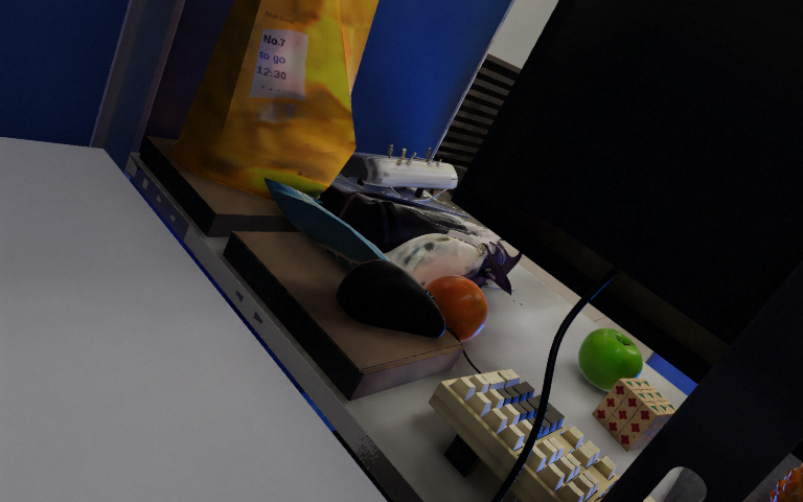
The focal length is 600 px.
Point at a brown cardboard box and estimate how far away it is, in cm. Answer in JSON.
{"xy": [352, 354], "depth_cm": 53.4}
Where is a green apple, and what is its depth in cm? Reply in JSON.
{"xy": [598, 359], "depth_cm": 75.5}
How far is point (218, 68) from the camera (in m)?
0.66
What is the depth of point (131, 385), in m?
0.43
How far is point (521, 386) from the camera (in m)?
0.59
